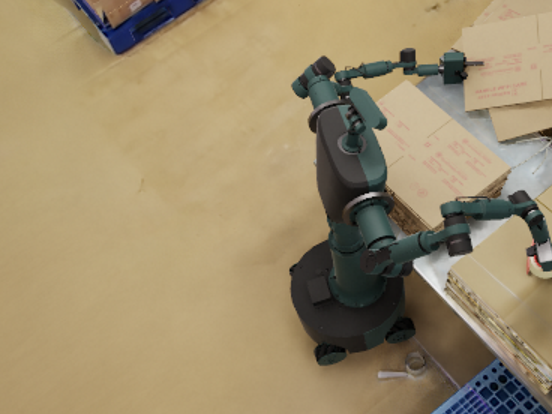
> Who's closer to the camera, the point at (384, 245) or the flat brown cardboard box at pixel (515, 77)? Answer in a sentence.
That would be the point at (384, 245).
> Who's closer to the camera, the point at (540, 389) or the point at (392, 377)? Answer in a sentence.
That would be the point at (540, 389).
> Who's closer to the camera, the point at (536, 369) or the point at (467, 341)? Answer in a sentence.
That would be the point at (536, 369).
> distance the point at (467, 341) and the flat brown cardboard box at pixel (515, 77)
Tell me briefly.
Estimated: 1.16 m.
